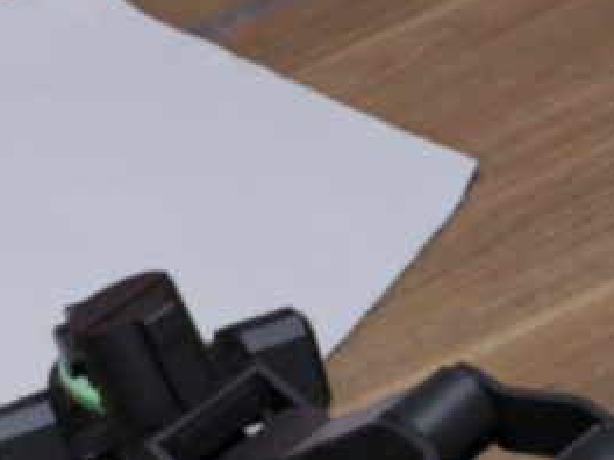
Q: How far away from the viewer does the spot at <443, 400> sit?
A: Somewhere near 3.6 feet.
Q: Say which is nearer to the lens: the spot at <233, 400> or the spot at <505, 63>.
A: Should be the spot at <233, 400>.
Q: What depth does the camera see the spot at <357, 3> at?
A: The depth is 6.1 feet.
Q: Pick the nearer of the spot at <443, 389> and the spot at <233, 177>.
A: The spot at <443, 389> is nearer.
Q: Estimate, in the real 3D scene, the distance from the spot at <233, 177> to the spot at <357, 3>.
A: Somewhere around 0.6 feet.
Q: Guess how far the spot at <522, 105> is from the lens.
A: The depth is 5.8 feet.
